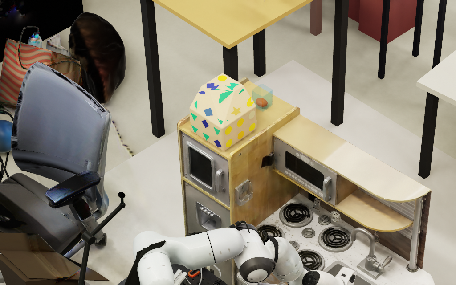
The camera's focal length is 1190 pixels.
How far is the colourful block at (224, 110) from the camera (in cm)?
455.0
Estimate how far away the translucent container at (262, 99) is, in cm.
459.0
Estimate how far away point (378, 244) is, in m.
4.614
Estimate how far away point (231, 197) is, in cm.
447.7
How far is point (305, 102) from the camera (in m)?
6.162
